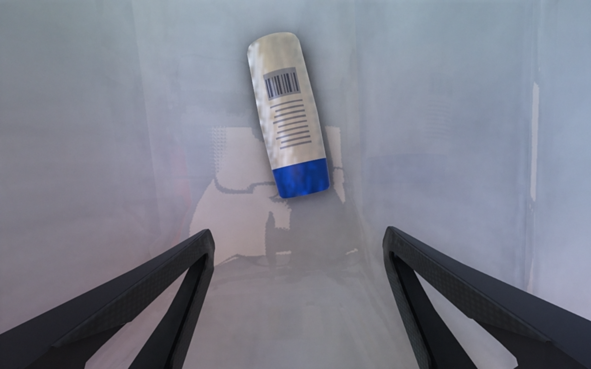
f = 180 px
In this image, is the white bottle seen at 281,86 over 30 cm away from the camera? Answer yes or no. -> no
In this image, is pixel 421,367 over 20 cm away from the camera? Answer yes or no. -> no
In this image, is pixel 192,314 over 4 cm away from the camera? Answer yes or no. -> yes
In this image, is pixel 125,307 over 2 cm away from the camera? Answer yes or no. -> yes
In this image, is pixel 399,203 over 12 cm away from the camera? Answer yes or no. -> yes
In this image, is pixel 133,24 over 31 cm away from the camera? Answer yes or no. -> no
